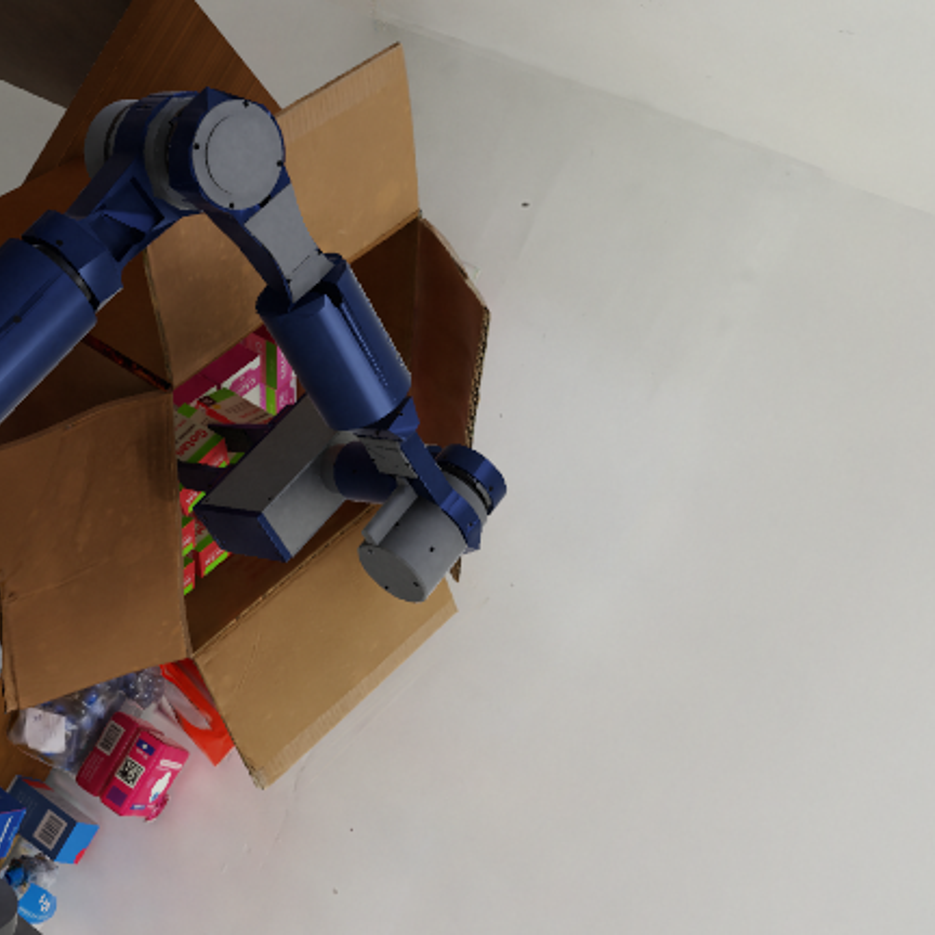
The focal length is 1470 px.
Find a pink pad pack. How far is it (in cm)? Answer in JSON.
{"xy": [122, 739], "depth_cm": 160.1}
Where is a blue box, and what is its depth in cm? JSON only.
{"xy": [68, 825], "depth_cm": 163.1}
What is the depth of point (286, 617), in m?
1.351
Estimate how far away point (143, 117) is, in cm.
81.5
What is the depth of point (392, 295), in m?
1.331
